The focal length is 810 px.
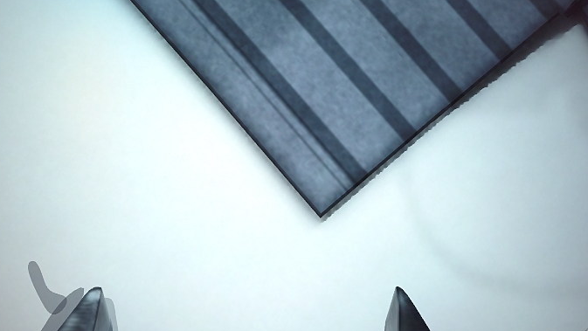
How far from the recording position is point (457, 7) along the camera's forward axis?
0.326m

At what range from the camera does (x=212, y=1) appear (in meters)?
0.325

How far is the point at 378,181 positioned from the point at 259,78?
6.3 cm

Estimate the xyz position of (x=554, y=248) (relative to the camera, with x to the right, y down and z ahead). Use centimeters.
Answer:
(10.3, 3.3, 32.2)

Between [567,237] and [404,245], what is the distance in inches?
2.57

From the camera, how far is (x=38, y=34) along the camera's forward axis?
0.325 metres

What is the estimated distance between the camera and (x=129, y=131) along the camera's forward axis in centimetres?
32.1

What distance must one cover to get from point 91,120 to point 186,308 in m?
0.084

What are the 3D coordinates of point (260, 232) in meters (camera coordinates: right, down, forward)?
(-0.013, 0.026, 0.317)

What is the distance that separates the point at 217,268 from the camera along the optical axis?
31.5 cm

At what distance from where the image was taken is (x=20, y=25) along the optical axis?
325 millimetres

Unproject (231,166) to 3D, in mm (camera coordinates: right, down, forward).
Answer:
(-25, 0, 321)

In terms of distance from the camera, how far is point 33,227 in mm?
313

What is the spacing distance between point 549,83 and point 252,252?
0.140m

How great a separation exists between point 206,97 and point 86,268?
8.2 centimetres

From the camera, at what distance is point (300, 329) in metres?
0.313

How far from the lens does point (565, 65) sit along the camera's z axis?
13.13 inches

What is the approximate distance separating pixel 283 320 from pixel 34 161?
0.381 feet
